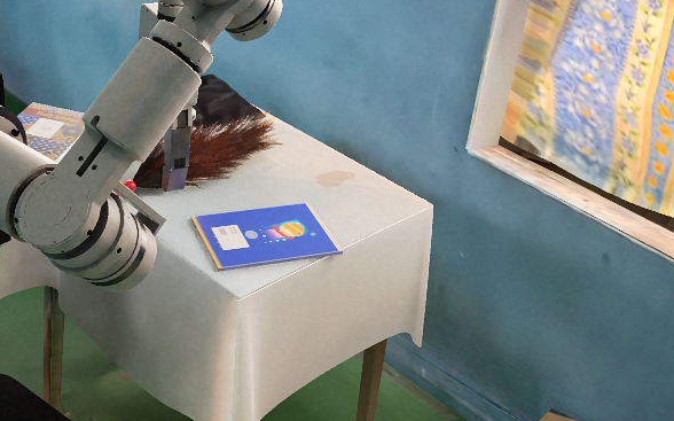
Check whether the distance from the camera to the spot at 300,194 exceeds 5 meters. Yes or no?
No
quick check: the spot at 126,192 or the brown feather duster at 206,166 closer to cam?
The spot at 126,192
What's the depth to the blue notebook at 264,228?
1.88 meters
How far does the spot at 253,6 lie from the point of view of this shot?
1.35 meters
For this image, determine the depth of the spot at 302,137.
2.20 meters
